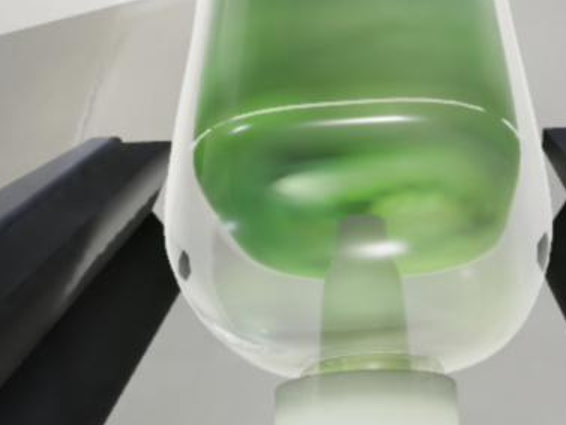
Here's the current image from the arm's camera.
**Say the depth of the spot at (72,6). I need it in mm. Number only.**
684

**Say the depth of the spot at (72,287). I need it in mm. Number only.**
80

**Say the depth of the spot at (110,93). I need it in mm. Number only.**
600

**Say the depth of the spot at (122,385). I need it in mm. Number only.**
86

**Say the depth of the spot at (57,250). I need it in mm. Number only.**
71

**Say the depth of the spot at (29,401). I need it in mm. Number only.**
71

